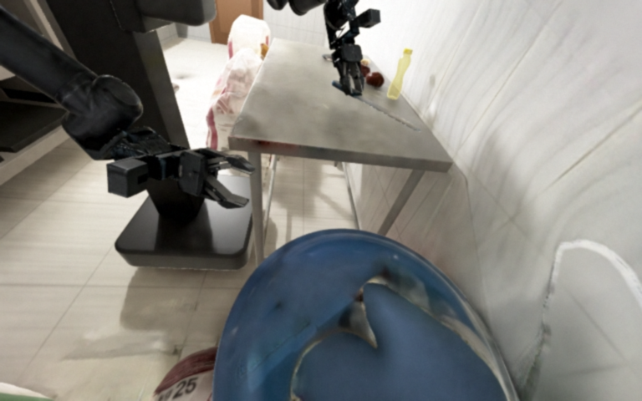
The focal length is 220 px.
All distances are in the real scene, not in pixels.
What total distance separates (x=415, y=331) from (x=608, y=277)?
0.299 meters

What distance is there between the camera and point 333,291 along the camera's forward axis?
18.38 inches

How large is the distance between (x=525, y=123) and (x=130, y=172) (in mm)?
727

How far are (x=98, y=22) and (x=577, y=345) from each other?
1230mm

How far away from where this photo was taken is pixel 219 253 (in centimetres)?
101.3

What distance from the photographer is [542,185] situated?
42.4 centimetres

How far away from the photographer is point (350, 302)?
0.456m

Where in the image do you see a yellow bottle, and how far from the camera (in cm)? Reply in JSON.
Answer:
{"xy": [399, 72], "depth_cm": 84.8}

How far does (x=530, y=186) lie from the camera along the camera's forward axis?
1.464 feet

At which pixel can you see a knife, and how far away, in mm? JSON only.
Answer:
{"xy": [358, 95], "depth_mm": 702}

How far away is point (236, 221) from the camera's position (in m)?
1.149

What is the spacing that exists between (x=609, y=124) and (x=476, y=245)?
12.66 inches

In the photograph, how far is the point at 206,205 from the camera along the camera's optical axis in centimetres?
119.4

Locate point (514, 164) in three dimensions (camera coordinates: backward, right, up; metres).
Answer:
(-0.481, 0.418, 0.077)

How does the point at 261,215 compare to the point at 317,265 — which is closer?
the point at 317,265

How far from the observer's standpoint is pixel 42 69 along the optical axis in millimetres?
341

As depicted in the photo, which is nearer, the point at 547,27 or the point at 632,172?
the point at 632,172

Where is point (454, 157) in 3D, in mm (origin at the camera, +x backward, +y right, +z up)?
(-659, 395, 127)

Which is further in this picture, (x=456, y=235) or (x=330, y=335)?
(x=456, y=235)
